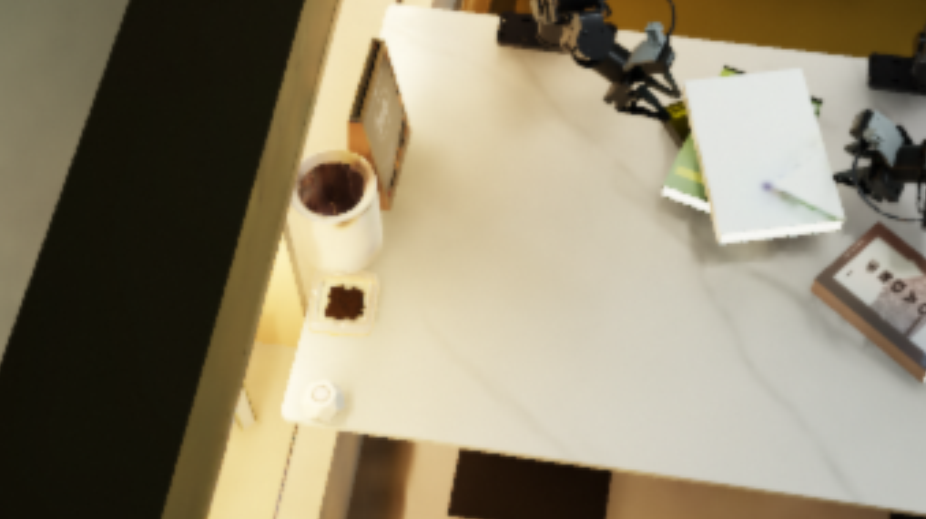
Edge to edge, the white book located at x=774, y=121 spans 19 centimeters.
The width across the translucent ashtray located at x=331, y=290 works out to 10 centimeters.
